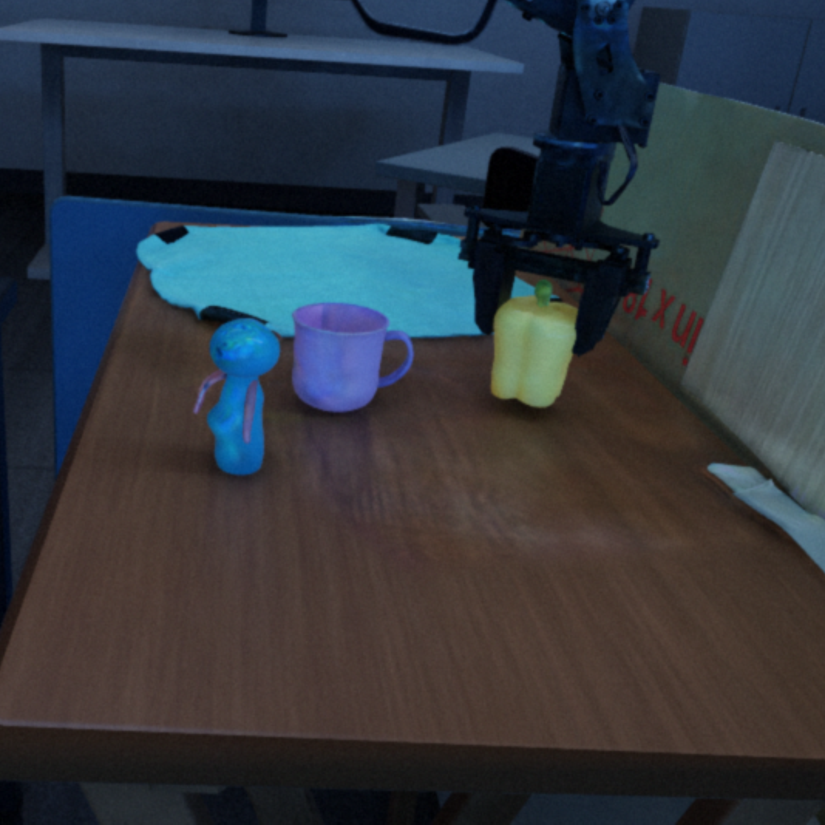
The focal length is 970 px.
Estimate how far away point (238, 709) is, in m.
0.306
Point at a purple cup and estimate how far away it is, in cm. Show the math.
Pixel: (345, 343)
Edges: (293, 357), (412, 357)
Span in pixels = 412 - 293 = 119 px
Actual span ≈ 6.4 cm
Distance from the camera = focal length × actual span / span in pixels = 970 × 6.4 / 119 = 52.2 cm
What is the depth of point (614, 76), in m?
0.460
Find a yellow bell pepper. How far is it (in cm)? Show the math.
Pixel: (524, 348)
Edges: (530, 406), (538, 281)
Span in pixels = √((538 - 530)² + (406 - 281)²) = 125 px
Actual span ≈ 6.7 cm
Distance from the camera = focal length × actual span / span in pixels = 970 × 6.7 / 125 = 52.0 cm
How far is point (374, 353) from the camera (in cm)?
51.0
